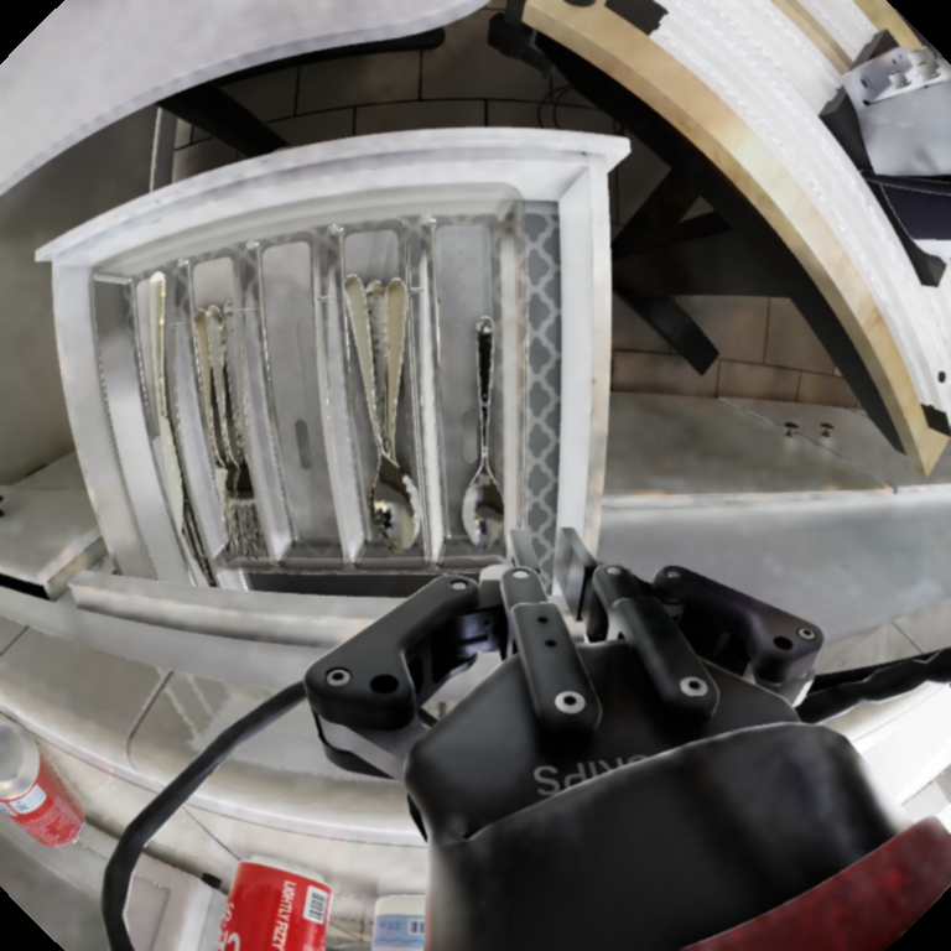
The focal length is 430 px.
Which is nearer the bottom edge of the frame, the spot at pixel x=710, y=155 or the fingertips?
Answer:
The fingertips are nearer the bottom of the frame than the spot at pixel x=710, y=155.
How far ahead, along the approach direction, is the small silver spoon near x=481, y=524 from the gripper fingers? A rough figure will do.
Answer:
Around 16cm forward.
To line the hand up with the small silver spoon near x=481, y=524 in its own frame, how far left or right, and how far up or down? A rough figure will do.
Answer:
Shift 2cm to the left and 5cm down.
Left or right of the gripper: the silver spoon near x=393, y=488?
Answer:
Hmm, left.
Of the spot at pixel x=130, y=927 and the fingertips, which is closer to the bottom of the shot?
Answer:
The spot at pixel x=130, y=927 is nearer the bottom of the shot than the fingertips.
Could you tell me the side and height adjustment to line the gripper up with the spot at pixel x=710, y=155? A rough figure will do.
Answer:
15cm to the right and 24cm up, roughly.
